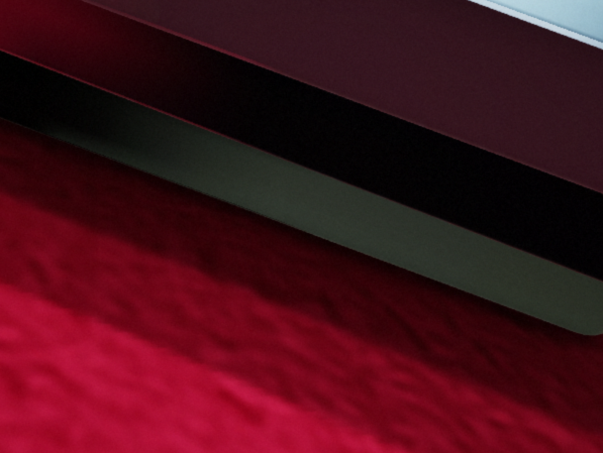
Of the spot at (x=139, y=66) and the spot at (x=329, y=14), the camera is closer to the spot at (x=329, y=14).
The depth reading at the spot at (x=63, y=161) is 21 cm.
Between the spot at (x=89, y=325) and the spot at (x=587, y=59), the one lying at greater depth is the spot at (x=89, y=325).
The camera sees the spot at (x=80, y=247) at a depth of 18 cm.
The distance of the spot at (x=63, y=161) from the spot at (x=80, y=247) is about 4 cm.
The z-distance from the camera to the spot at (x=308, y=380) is 17 cm.
